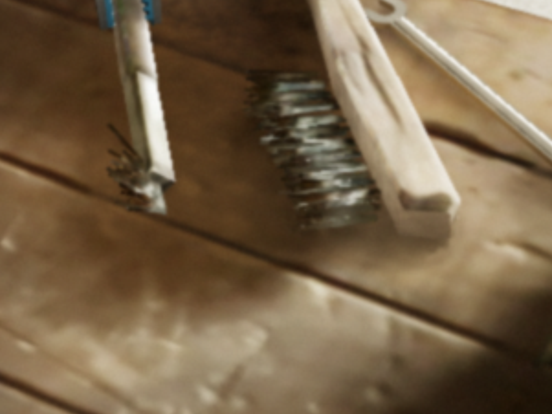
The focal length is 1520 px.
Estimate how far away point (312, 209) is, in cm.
67.0
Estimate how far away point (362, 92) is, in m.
0.704
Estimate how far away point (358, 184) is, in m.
0.666
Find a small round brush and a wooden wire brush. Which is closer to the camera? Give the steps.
Small round brush: at (158, 163), depth ~ 62.9 cm
Wooden wire brush: at (353, 44), depth ~ 73.0 cm
Depths: 62.9 < 73.0
Closer: small round brush
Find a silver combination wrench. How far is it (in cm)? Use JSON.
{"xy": [521, 125], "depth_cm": 70.7}
